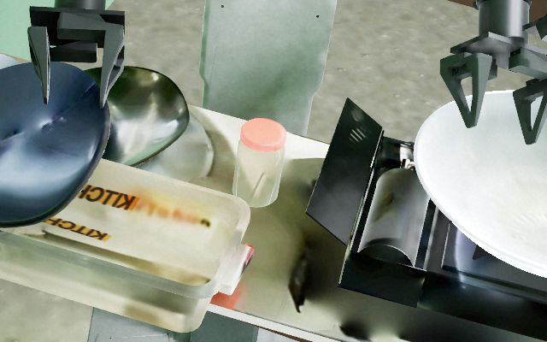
Is the surface at x=79, y=58 less than 0.7 meters out from the lens? Return a boolean. false
For this image, is the clear jar located at x=252, y=163 less than 0.96 meters away from the camera? Return a boolean. false
what is distance of the grey gas canister located at x=383, y=227 to the camera
Tell me briefly. Its depth is about 1.19 meters.
Need depth of the surface at x=441, y=197 from the camera. Tell me briefly. The camera is 1.17 meters from the surface at x=441, y=197.
How much distance separates the camera from the surface at x=497, y=221? Tell me briefly. I'd estimate 1.22 meters.
Give the 3D distance separating the surface at x=79, y=58 and the grey gas canister located at x=383, y=227. Tell me briefly. Around 0.39 meters, point to point.
What's the depth to the surface at x=83, y=61? Tell me briefly. The depth is 1.19 meters.
